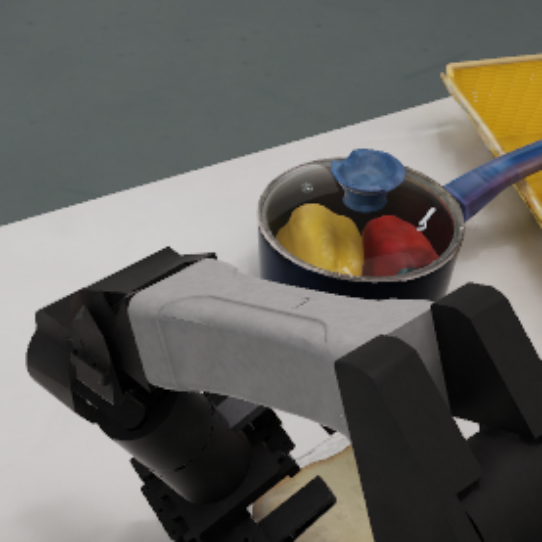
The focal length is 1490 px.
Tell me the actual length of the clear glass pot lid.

17 cm

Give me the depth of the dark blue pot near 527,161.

129 cm

